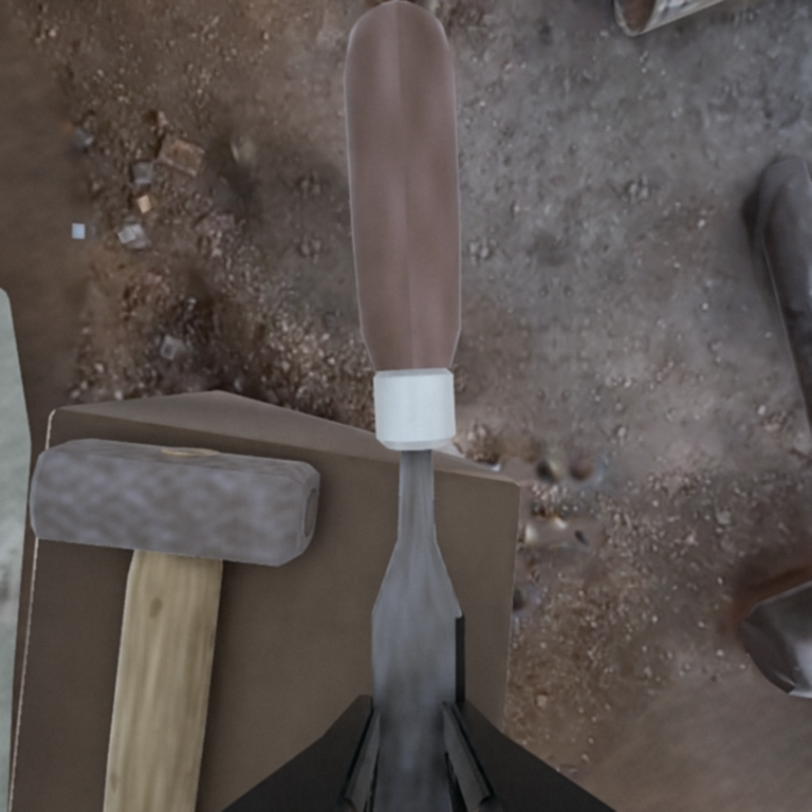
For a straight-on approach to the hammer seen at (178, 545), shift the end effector 8.5 centimeters to the left and 3.9 centimeters up.
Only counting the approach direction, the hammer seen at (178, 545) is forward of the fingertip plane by 3.5 centimeters.
